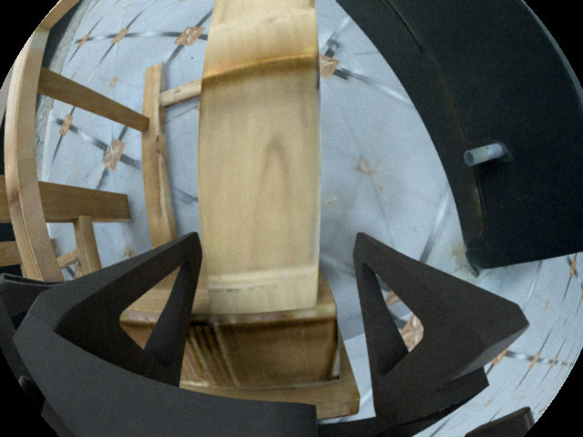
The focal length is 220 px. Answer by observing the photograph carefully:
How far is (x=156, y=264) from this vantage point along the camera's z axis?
2.50 inches

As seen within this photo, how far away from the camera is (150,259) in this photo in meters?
0.061

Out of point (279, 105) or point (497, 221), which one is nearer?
point (279, 105)

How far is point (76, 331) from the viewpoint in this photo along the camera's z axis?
0.027 m

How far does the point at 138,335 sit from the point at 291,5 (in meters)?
0.186

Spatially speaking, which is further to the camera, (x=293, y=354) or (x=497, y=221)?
(x=497, y=221)

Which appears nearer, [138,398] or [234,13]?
[138,398]

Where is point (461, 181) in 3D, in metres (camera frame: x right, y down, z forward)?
(0.326, -0.071, 0.329)

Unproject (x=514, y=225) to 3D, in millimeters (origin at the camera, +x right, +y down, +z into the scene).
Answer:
(363, 11, 226)

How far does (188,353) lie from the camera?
93mm

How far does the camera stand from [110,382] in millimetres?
19

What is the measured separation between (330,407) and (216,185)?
117 millimetres

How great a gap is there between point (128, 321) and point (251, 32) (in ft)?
0.522

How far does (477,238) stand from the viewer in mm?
318

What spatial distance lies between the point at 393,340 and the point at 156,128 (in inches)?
19.05

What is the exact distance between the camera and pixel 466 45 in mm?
184

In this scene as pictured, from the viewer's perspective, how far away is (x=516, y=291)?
0.310 meters
